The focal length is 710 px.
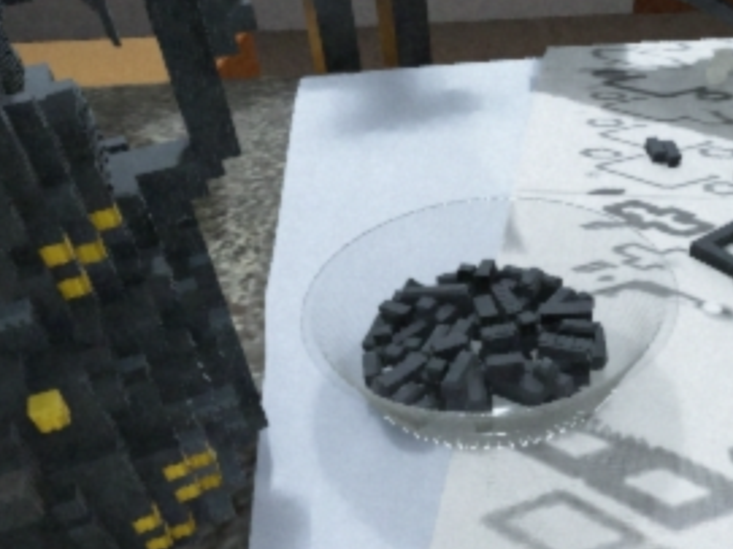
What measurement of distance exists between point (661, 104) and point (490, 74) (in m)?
0.141

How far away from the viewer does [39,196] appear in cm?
21.4

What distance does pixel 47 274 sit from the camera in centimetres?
21.9

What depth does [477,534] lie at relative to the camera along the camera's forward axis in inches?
9.22

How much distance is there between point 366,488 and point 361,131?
0.323 m

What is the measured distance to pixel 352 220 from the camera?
430 mm

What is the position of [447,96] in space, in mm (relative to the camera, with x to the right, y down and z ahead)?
(66, -128, 566)

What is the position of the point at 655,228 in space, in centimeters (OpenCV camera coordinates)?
(15.8, -2.3, 37.9)

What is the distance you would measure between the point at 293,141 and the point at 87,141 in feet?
0.977

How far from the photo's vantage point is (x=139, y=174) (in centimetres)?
26.3

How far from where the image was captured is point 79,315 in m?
0.228

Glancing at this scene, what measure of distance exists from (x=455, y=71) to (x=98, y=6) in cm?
28.8

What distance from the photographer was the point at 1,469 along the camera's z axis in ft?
0.663

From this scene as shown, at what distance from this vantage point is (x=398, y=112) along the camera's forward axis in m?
0.551

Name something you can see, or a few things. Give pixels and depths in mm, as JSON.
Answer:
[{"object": "clear plastic bowl", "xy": [371, 277], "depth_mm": 331}]
